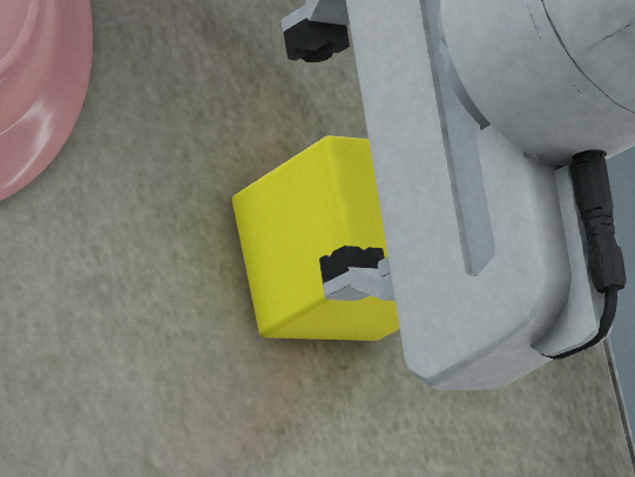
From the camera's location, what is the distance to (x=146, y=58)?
118.5cm

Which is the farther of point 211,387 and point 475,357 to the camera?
point 211,387

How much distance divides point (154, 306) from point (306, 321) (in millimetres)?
60

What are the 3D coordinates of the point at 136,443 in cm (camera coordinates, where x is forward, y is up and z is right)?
(111.2, -7.5, -6.6)

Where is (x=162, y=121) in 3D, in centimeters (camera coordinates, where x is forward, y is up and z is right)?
(117.8, 4.5, -6.0)

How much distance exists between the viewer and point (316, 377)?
46.35 inches

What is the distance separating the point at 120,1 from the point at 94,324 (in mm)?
141

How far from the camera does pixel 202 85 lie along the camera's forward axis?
3.929 feet

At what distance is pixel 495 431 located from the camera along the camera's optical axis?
122.6cm

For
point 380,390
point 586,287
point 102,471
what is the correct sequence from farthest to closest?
point 380,390 → point 102,471 → point 586,287

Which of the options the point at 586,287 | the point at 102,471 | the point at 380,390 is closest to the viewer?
the point at 586,287

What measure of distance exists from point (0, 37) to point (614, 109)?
0.265m

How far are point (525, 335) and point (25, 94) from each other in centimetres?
23.7

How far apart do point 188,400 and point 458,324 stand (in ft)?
0.539

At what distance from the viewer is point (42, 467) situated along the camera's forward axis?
108.2cm

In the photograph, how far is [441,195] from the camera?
101.3 centimetres

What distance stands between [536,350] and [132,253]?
208mm

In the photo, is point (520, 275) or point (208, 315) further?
point (208, 315)

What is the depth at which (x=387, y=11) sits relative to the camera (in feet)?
3.412

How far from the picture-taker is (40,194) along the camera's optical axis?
3.698 ft

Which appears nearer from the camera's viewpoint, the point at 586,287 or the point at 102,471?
the point at 586,287

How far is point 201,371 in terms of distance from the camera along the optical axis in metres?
1.143

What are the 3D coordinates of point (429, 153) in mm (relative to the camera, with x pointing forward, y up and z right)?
(1020, 28, 37)
